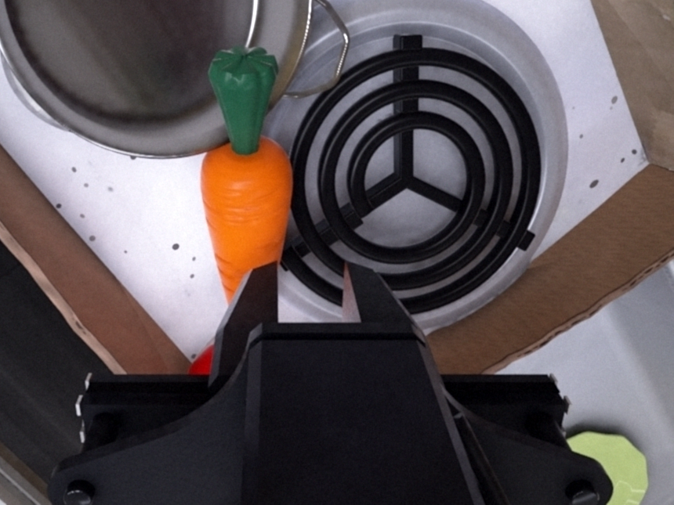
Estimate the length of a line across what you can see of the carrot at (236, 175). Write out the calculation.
Real size ≈ 2.8 cm
Edges: (200, 175), (292, 175)
Size in pixels = 292 − 200 = 92 px
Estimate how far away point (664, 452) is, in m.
0.405
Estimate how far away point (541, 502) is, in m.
0.117
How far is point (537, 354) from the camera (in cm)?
36.6
